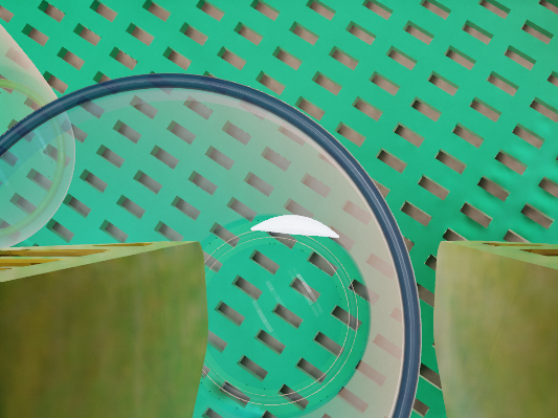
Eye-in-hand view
> Is the gripper currently to the right of the point at column 468, row 233, so that it must move left? Write 1 for yes and 0 for no.
0
> If we only count the gripper's forward direction, how far is the point at column 468, row 233 from the fingertips? Tell me briefly.
About 7.9cm along the axis.
> Before grasping the green basket at column 366, row 67, what lateral and vertical alignment move is needed? Reply in plain English.
Needs 1.0cm to the right and 0.9cm up to point at the green basket at column 366, row 67.
> sideways + vertical offset from gripper axis to the point at column 444, row 96
Tell me briefly.
You'd go 2.8cm to the right and 0.3cm up.
